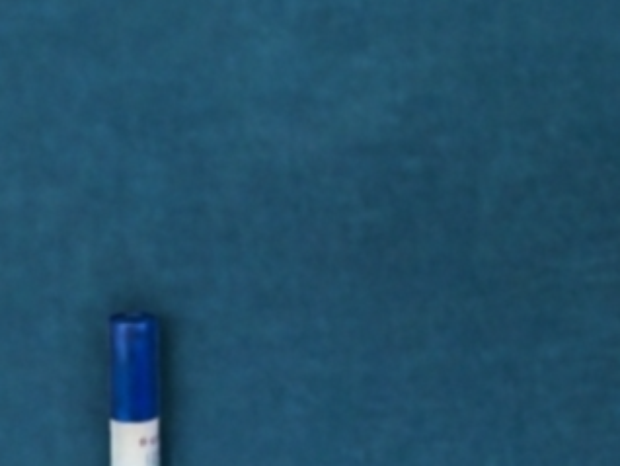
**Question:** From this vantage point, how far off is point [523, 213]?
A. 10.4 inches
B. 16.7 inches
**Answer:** B. 16.7 inches

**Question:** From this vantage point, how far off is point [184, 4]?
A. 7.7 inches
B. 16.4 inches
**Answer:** B. 16.4 inches

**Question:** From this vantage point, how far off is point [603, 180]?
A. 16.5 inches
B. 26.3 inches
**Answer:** A. 16.5 inches

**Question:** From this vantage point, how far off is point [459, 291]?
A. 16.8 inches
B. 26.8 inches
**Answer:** A. 16.8 inches

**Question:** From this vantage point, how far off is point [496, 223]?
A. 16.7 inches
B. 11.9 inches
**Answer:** A. 16.7 inches

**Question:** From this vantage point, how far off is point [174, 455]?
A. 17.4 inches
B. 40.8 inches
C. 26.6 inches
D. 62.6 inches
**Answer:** A. 17.4 inches

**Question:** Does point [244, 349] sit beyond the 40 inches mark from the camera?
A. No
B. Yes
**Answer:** A. No

